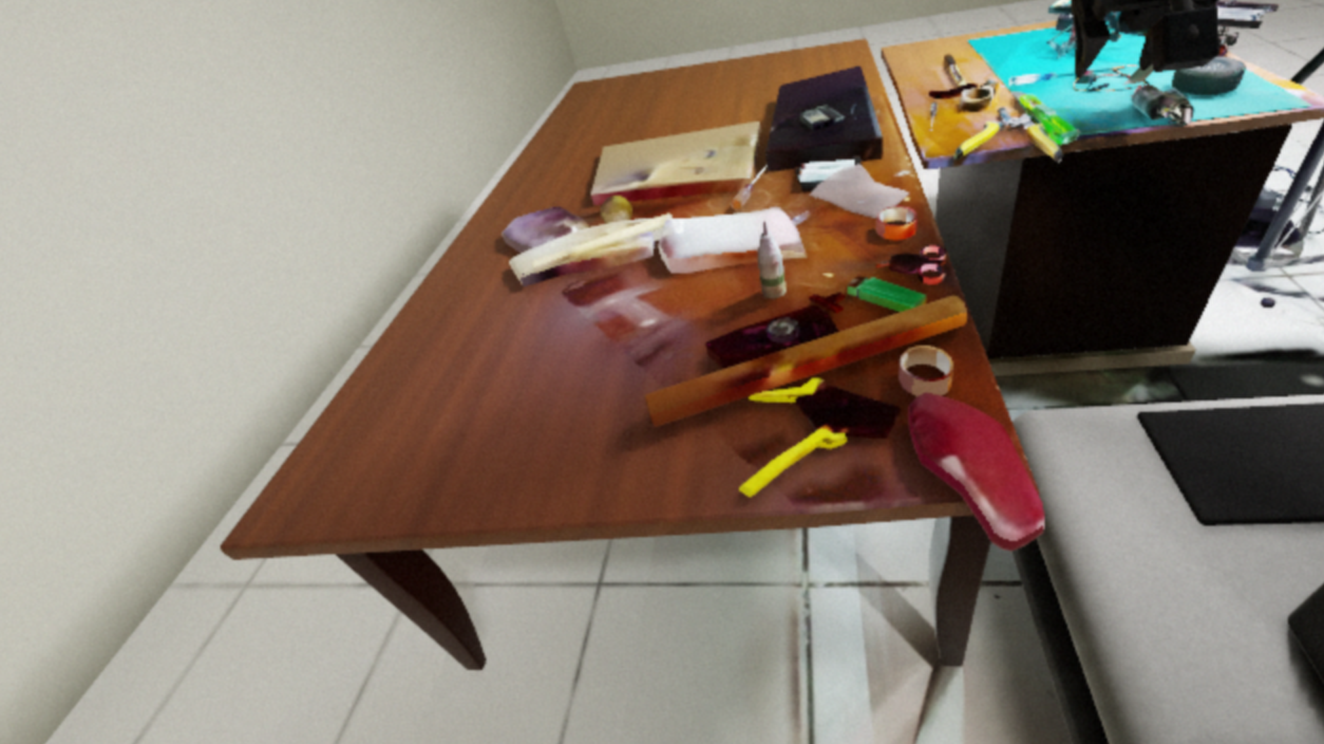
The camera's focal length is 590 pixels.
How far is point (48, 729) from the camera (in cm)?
81.6
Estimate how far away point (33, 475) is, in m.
0.820
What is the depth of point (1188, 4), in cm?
49.7
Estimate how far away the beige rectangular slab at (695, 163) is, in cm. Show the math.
Real size ≈ 24.5 cm
Opposite edges: (594, 180), (757, 154)
Apparent size = √((757 - 594)² + (180 - 154)²) = 165 px
Depth = focal length × real size / apparent size = 590 × 24.5 / 165 = 87.6 cm
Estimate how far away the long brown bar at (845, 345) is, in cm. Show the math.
Real size ≈ 29.3 cm
Opposite edges: (647, 411), (964, 307)
Apparent size = √((964 - 647)² + (411 - 307)²) = 334 px
Depth = focal length × real size / apparent size = 590 × 29.3 / 334 = 51.8 cm
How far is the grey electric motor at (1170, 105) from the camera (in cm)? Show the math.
Real size ≈ 7.9 cm
Opposite edges: (1130, 96), (1193, 111)
Apparent size = √((1193 - 1130)² + (111 - 96)²) = 65 px
Depth = focal length × real size / apparent size = 590 × 7.9 / 65 = 71.7 cm
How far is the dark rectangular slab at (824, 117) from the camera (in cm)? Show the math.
Real size ≈ 15.4 cm
Opposite edges: (771, 123), (875, 112)
Apparent size = √((875 - 771)² + (123 - 112)²) = 105 px
Depth = focal length × real size / apparent size = 590 × 15.4 / 105 = 86.5 cm
